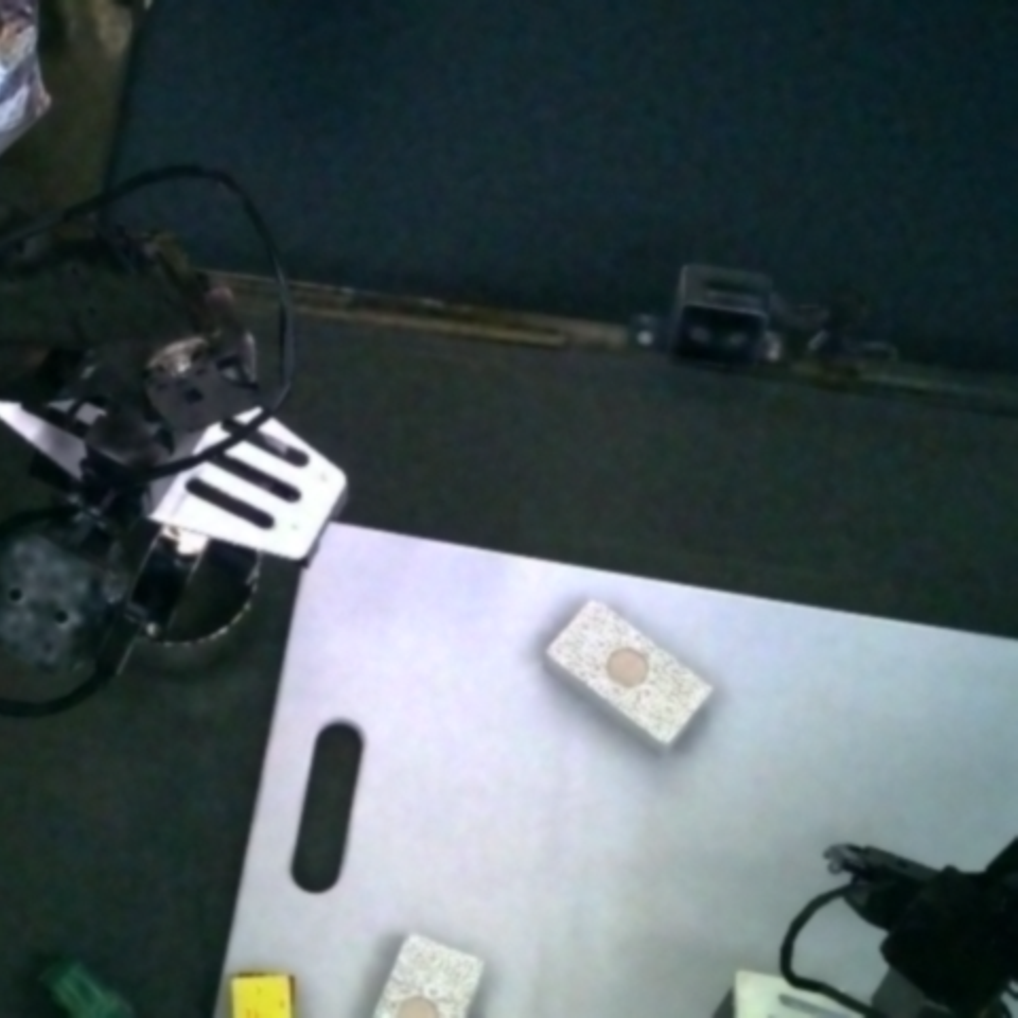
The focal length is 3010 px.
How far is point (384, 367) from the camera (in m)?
1.458
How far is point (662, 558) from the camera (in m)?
1.423
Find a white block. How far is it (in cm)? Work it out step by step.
Position in the image: (586, 645)
Endpoints: (564, 629), (689, 725)
Size in pixels = √((689 - 564)² + (725 - 629)²) = 158 px
Actual size ≈ 7.2 cm
Depth = focal length × actual size / size in pixels = 3010 × 7.2 / 158 = 137.2 cm
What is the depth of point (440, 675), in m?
1.391
